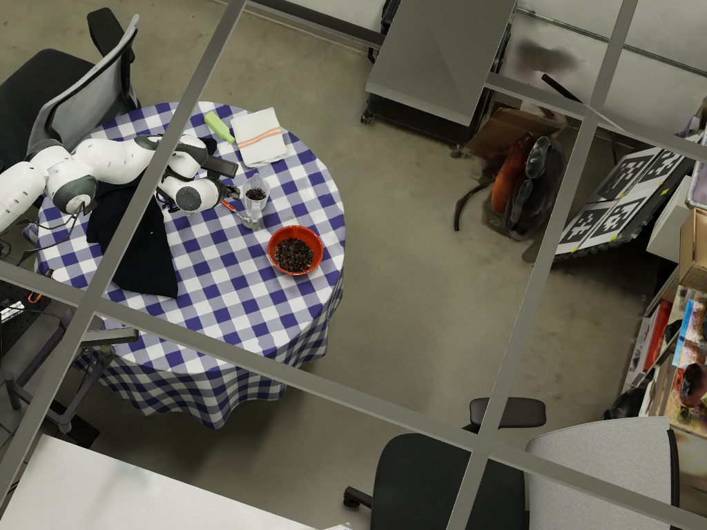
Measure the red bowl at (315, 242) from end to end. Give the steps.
Physical span ≈ 16.5 cm
Edges: (267, 250), (323, 250)
Span in pixels = 323 - 267 = 56 px
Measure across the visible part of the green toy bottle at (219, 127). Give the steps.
Physical span ≈ 12.3 cm
Edges: (206, 114), (233, 142)
Span in pixels = sqrt((233 - 206)^2 + (142 - 114)^2) = 39 px
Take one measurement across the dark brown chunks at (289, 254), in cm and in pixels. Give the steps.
Physical span ≈ 11.7 cm
Edges: (274, 254), (313, 254)
Span in pixels = 313 - 274 = 39 px
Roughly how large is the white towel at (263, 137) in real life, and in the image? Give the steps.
Physical span ≈ 14.1 cm
Edges: (237, 145), (281, 132)
Span in pixels = sqrt((281 - 237)^2 + (145 - 132)^2) = 46 px
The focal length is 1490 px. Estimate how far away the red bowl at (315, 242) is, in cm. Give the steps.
Distance from the camera = focal length * physical span / span in pixels = 1490 * 16.5 / 56 = 439.0 cm
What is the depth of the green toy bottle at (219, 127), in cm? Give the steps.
Distance from the camera = focal length * physical span / span in pixels = 1490 * 12.3 / 39 = 469.9 cm
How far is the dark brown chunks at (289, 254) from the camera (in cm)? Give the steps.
Distance from the camera = focal length * physical span / span in pixels = 1490 * 11.7 / 39 = 447.0 cm
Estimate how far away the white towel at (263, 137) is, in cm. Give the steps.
Distance from the camera = focal length * physical span / span in pixels = 1490 * 14.1 / 46 = 456.7 cm
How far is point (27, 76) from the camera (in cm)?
492.9
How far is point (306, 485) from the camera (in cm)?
488.2
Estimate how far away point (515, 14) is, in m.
5.188
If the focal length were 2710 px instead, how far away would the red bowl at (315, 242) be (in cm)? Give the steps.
Distance from the camera = focal length * physical span / span in pixels = 2710 * 16.5 / 56 = 798.5 cm
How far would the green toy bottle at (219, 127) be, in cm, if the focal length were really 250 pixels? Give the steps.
Distance from the camera = focal length * physical span / span in pixels = 250 * 12.3 / 39 = 78.8 cm
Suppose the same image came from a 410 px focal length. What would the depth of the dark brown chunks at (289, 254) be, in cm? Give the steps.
Distance from the camera = focal length * physical span / span in pixels = 410 * 11.7 / 39 = 123.0 cm
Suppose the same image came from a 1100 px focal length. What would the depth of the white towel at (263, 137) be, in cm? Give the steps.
Distance from the camera = focal length * physical span / span in pixels = 1100 * 14.1 / 46 = 337.2 cm
